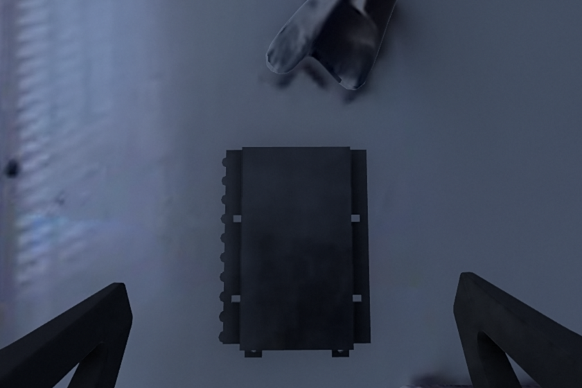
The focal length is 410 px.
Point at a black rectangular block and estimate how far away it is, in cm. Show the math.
Location: (278, 275)
Edges: (294, 147), (294, 350)
Size in pixels = 350 - 147 = 203 px
Physical size ≈ 9.0 cm
Depth = focal length × physical size / size in pixels = 410 × 9.0 / 203 = 18.2 cm
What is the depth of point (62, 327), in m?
0.083
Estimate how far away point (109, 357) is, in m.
0.100
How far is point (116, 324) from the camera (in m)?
0.104
